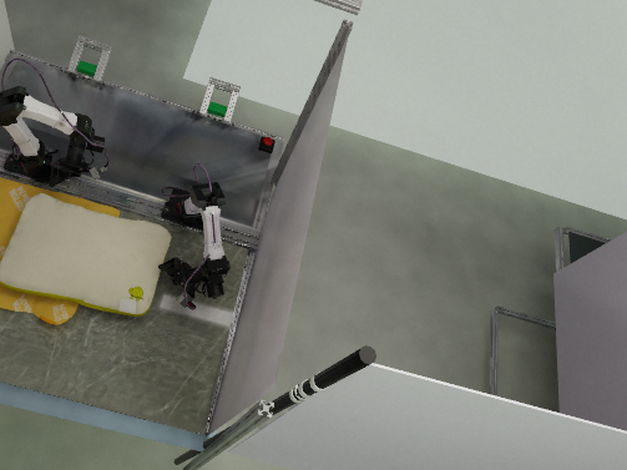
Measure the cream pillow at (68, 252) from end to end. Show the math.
Actual size ≈ 52.5 cm
Endpoints: (11, 237), (159, 276)
Size in pixels = √((159 - 11)² + (276 - 237)²) = 153 px
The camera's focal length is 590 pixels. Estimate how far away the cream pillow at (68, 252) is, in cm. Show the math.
Distance from the camera = focal length × actual size / size in pixels = 590 × 52.5 / 153 = 202.5 cm
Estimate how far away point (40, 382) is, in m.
1.945
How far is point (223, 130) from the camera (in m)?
2.567
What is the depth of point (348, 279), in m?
3.259
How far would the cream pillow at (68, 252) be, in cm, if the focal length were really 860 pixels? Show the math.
Distance from the camera = focal length × actual size / size in pixels = 860 × 52.5 / 153 = 295.1 cm
